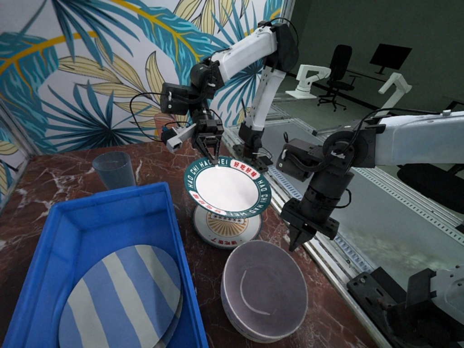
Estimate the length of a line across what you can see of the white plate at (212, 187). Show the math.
Physical size ≈ 19.6 cm
Edge pixels: (184, 173), (270, 201)
Size in the image = √((270 - 184)² + (201 - 173)²) = 90 px
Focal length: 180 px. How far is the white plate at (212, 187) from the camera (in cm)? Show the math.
Depth = focal length × physical size / size in the image = 180 × 19.6 / 90 = 39.2 cm
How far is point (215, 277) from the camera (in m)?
0.401
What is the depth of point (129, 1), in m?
0.534
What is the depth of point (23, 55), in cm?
51.5
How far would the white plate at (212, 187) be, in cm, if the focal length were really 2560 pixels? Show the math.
Depth = focal length × physical size / size in the image = 2560 × 19.6 / 90 = 557.5 cm
